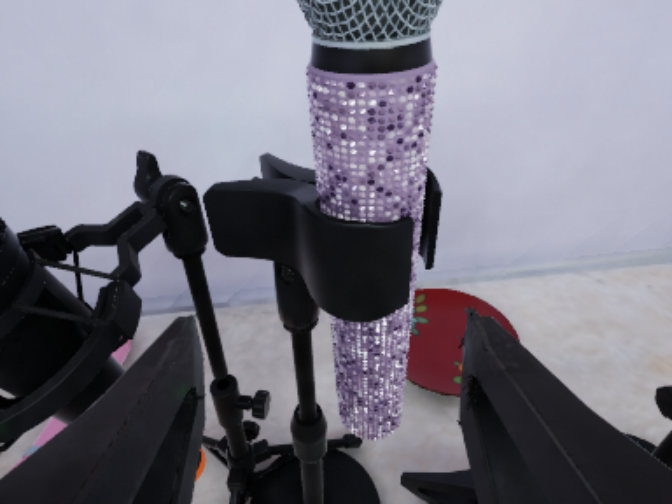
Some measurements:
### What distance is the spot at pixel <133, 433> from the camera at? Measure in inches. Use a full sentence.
The range from the camera to the spot at pixel <133, 433> is 2.7 inches.

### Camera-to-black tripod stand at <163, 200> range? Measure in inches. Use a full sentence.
The range from the camera to the black tripod stand at <163, 200> is 7.8 inches.

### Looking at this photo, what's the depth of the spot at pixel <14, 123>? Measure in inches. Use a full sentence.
Seen from the camera, the spot at pixel <14, 123> lies at a depth of 17.2 inches.

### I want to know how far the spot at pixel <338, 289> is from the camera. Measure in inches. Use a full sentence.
The photo places the spot at pixel <338, 289> at a depth of 6.4 inches.

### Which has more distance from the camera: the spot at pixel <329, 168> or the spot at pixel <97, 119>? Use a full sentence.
Between the spot at pixel <329, 168> and the spot at pixel <97, 119>, the one that lies farther from the camera is the spot at pixel <97, 119>.

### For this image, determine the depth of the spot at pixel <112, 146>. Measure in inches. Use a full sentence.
The camera depth at the spot at pixel <112, 146> is 18.3 inches.

